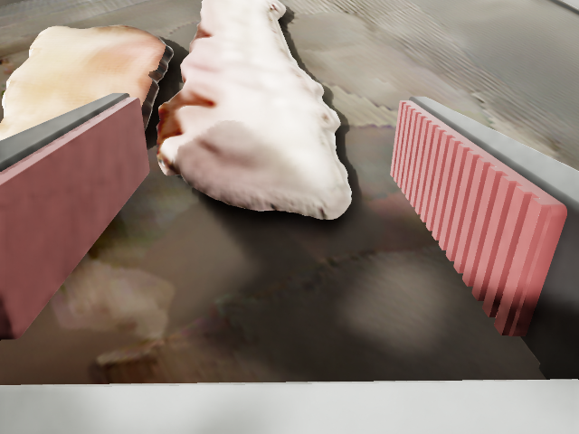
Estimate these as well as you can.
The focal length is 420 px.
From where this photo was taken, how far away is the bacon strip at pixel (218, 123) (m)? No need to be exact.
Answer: 0.14
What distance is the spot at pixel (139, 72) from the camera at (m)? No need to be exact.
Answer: 0.16
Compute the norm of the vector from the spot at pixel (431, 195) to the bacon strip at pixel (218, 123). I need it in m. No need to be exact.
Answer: 0.08
